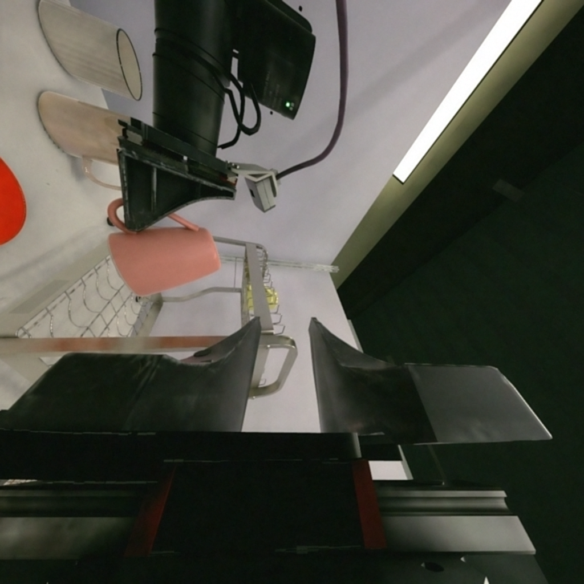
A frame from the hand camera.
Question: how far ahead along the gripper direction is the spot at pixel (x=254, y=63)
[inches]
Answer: 6.2 in

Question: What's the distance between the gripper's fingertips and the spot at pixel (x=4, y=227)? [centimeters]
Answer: 34.8 cm

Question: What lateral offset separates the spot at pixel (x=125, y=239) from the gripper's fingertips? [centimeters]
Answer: 18.3 cm to the left

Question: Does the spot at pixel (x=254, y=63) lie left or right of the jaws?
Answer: left

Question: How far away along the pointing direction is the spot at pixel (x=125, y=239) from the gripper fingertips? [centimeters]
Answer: 8.9 cm

